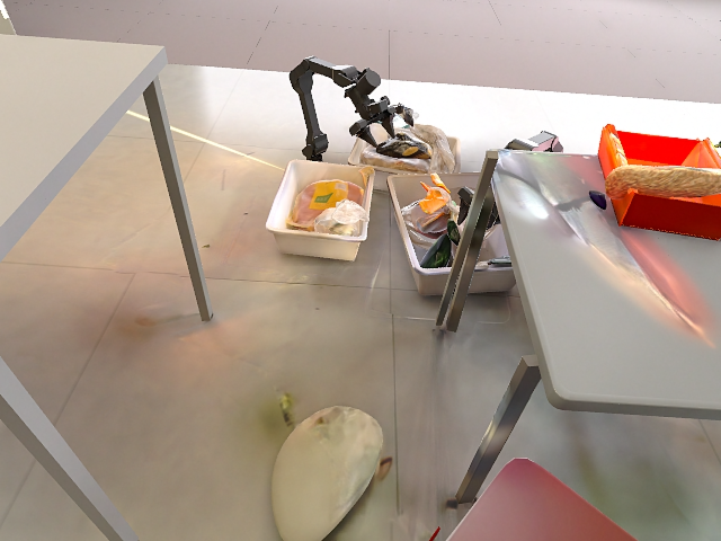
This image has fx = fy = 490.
Out of the spot at pixel (8, 103) and the white tray seen at (301, 242), which is closer in?
the spot at pixel (8, 103)
What is the distance between the spot at pixel (8, 103) and the white tray seen at (301, 242), measured point to point? Roughly is fine. Say it as you would aloud.
ninety-two centimetres
What depth does the camera see the spot at pixel (631, 306) at? Roughly is fine. Say it as you would aloud.
seventy-nine centimetres
